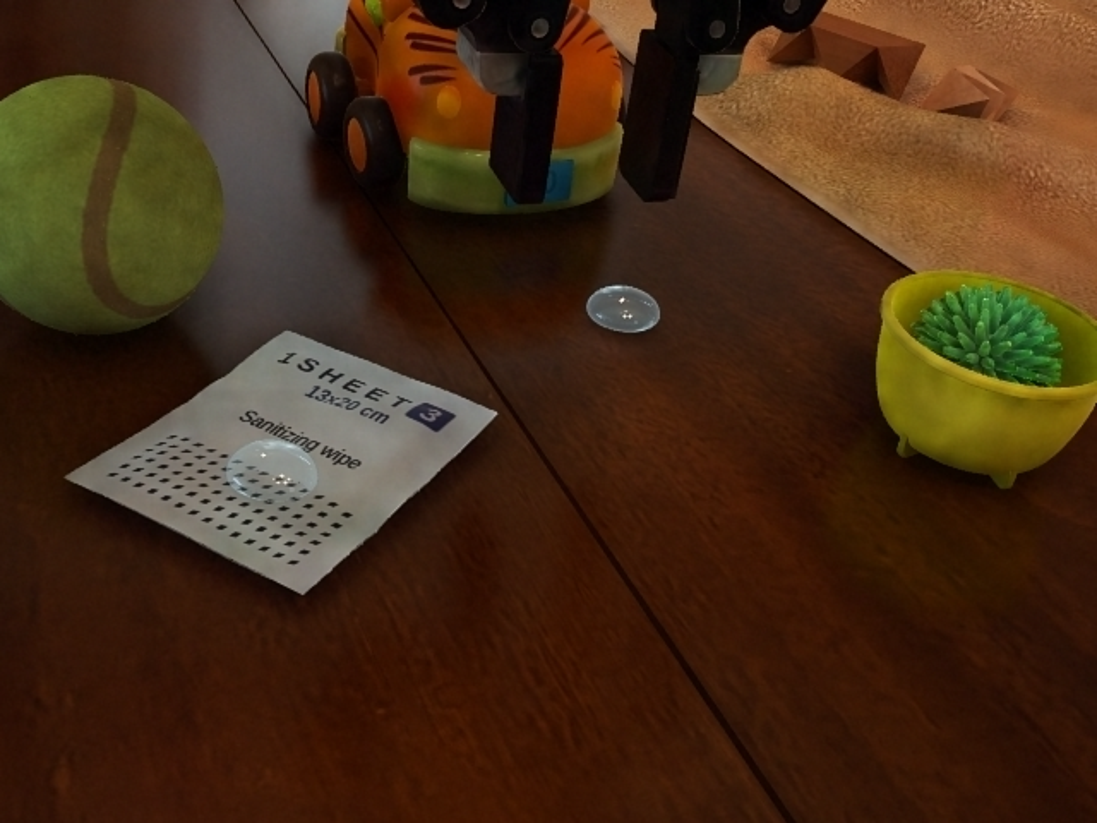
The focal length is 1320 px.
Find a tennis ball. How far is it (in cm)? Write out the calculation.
Location: (112, 163)
Edge pixels: (112, 79), (112, 334)
Apparent span = 334 - 79 = 255 px
Actual span: about 6.1 cm
Distance = focal length * actual span / apparent span = 1320 * 6.1 / 255 = 31.6 cm
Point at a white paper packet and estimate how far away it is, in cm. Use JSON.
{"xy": [355, 408], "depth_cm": 31.6}
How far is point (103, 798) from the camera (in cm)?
22.2
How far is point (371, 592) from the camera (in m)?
0.273
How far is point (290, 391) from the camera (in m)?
0.321
